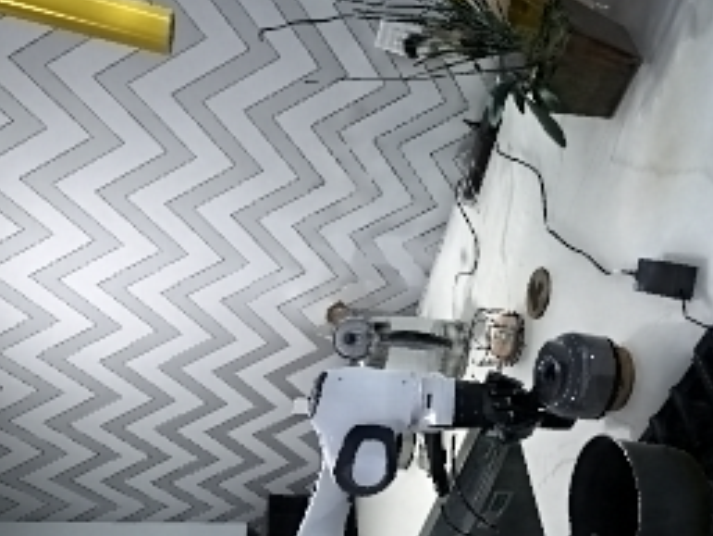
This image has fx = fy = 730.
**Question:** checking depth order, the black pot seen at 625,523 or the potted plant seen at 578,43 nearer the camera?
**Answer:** black pot

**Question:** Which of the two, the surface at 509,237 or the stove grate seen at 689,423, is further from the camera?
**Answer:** surface at 509,237

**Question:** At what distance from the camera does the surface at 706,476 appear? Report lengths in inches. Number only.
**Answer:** 30.0

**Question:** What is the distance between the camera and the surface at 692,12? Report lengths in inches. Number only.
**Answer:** 40.0

